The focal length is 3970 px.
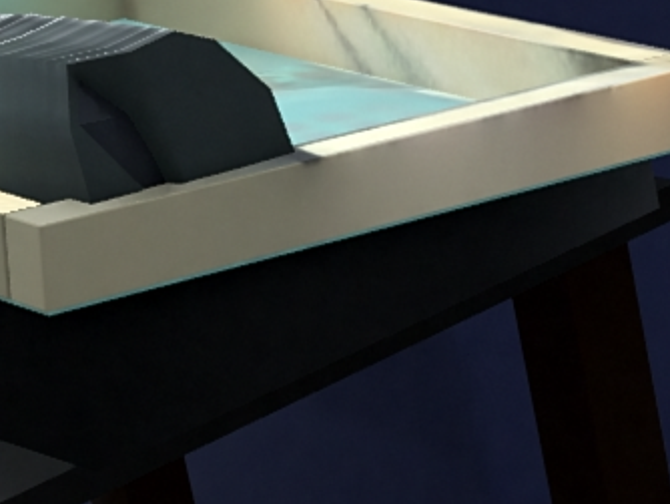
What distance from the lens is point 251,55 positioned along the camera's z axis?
2144mm

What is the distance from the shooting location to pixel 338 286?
5.933 feet

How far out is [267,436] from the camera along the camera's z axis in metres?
2.773

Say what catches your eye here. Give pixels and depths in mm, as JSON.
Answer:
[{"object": "dark roll", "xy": [183, 111], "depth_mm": 1728}]

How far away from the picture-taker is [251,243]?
1.748 metres

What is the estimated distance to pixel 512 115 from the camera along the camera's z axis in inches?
72.06

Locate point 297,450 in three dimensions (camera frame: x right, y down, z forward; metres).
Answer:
(-0.026, 0.138, 2.749)

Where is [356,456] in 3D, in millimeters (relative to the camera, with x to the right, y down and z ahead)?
(14, 139, 2694)

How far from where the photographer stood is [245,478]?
2.816 metres

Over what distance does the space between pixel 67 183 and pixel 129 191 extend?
27 mm

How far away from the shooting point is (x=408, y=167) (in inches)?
70.74

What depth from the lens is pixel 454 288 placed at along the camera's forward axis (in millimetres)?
1852

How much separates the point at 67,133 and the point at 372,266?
0.185 meters

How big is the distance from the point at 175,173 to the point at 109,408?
0.107 metres

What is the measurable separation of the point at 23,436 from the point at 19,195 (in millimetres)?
114
